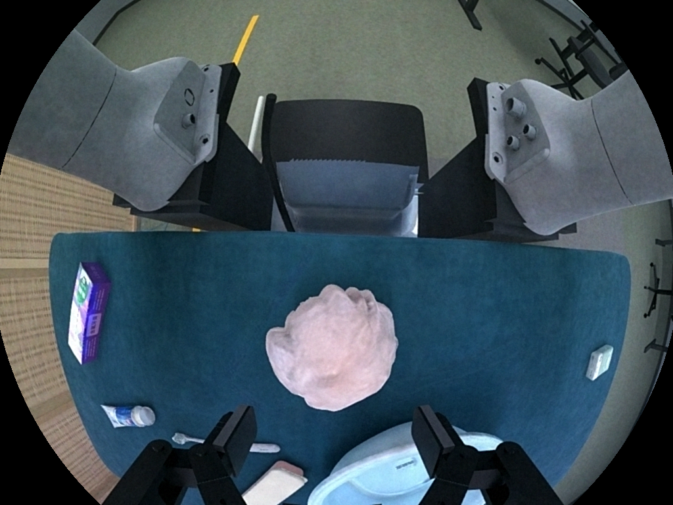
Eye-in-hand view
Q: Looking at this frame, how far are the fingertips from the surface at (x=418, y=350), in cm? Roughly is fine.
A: That's about 17 cm.
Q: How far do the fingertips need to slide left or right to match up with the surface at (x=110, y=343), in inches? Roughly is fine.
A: For the surface at (x=110, y=343): 15 in left.
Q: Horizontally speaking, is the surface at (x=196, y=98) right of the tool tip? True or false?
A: False.
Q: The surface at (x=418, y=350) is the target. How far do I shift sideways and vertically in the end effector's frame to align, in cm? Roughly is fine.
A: The gripper should go 10 cm right and 2 cm down.
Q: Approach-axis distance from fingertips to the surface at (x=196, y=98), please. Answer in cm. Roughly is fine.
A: 10 cm ahead.
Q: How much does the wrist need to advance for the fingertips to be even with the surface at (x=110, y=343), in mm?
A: Around 143 mm to go.
